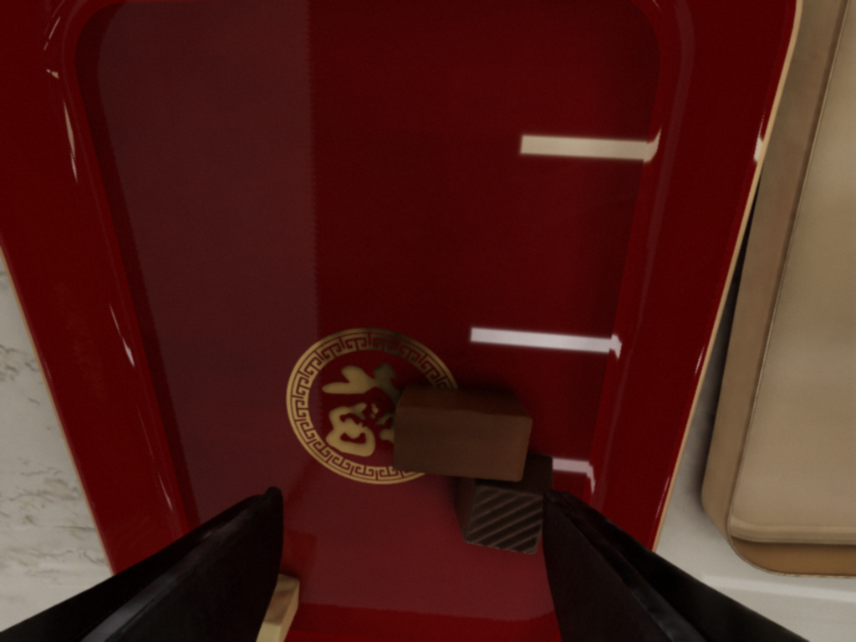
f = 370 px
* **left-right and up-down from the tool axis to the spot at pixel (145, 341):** left: 85 mm, up: 48 mm
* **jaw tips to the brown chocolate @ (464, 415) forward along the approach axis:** 17 mm
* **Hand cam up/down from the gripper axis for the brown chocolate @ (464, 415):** up
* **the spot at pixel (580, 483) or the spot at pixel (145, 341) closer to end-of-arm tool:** the spot at pixel (580, 483)
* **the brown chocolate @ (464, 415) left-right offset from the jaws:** right: 13 mm
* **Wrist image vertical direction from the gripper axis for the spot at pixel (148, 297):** up
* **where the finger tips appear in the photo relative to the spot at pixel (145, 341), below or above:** below
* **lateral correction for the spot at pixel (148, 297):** left: 80 mm
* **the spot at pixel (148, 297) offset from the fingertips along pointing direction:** 27 mm
